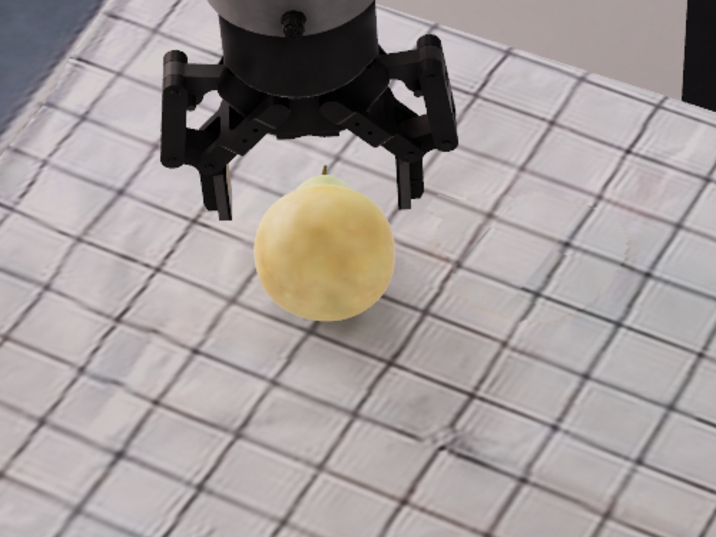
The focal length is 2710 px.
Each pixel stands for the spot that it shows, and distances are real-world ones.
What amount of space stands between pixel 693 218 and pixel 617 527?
0.686 feet

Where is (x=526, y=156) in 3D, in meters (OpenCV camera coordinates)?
(0.094, -0.062, 1.516)

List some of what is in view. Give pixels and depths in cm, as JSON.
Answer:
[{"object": "yellow fruit", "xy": [310, 241], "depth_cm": 139.4}]

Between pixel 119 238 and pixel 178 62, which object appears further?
pixel 119 238

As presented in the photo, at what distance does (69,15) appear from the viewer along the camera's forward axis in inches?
63.29

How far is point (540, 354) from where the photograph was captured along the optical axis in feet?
4.674

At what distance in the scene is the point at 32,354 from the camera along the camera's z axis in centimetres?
144.2

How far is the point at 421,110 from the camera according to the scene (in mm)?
1542

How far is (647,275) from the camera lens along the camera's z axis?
1456 millimetres

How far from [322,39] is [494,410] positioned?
0.812 feet

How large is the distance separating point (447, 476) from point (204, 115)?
0.953 feet

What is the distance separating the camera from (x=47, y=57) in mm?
1585

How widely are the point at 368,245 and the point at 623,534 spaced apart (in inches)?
7.81

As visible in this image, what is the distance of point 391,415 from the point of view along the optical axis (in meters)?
1.404

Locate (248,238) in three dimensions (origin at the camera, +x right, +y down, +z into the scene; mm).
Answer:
(-60, -16, 1487)

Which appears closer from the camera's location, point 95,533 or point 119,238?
point 95,533

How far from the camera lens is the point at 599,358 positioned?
1421 mm

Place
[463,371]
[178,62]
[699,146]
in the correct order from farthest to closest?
1. [699,146]
2. [463,371]
3. [178,62]
